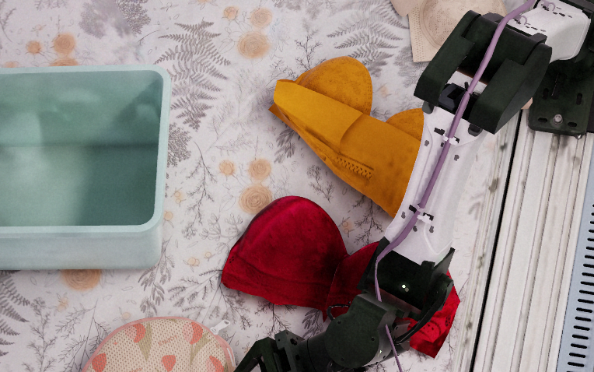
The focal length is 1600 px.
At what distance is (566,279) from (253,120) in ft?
1.388

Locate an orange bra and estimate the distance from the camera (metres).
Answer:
(356,135), 1.868 metres

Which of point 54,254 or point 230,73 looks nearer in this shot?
point 54,254

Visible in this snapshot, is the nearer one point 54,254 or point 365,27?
point 54,254

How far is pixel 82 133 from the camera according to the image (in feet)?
6.275

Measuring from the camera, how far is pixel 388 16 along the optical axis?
199.3 centimetres

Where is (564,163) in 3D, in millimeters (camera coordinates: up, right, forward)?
(26, 315, 1878)

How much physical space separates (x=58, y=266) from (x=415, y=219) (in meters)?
0.464

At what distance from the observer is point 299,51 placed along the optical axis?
77.86 inches

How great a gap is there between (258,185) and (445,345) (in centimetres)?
29.8

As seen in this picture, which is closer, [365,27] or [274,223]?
[274,223]

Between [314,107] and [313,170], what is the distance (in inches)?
3.00

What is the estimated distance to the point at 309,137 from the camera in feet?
6.159

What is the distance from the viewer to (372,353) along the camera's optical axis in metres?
1.593

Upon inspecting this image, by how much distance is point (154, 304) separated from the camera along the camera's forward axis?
72.16 inches

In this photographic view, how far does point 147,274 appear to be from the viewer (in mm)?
1851

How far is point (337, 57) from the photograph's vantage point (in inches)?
76.50

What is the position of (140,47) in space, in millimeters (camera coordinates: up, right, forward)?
(173, -196, 1996)
